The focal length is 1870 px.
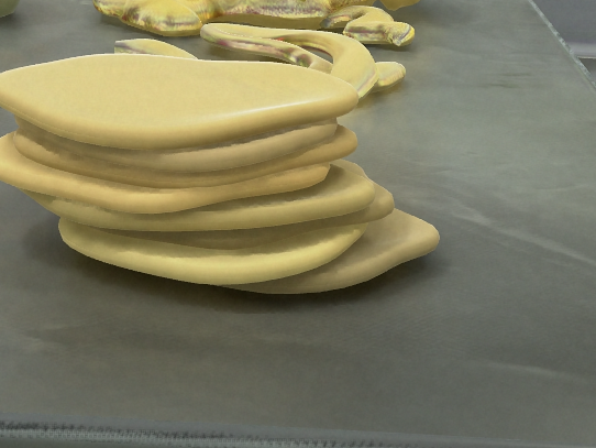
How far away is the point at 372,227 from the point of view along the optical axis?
17.26 inches

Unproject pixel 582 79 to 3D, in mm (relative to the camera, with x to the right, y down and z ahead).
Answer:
(96, -49, 631)

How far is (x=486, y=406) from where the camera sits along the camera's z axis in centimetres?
35.4

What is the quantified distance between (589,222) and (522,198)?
0.023 meters

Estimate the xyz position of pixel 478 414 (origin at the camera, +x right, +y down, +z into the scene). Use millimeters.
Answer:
(34, 36, 350)

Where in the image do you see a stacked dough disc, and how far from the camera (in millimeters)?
(63, 186), 402 millimeters

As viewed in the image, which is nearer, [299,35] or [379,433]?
[379,433]

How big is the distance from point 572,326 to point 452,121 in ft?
0.569

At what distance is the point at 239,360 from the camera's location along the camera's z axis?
0.368 metres

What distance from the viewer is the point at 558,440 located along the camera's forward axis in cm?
34.1

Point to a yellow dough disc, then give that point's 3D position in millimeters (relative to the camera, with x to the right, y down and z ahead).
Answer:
[72, 106], at (-50, -26, 410)

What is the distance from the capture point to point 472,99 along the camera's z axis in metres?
0.593

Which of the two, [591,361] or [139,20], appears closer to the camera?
[591,361]

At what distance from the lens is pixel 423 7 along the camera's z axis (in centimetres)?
73.9

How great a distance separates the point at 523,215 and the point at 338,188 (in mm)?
77

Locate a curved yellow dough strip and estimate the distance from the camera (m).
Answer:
[365, 78], 0.579 m

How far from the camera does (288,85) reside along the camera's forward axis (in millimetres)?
438

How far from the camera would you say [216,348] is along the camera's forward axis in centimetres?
37.3

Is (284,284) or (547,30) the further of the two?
(547,30)

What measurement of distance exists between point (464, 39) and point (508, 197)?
0.203m
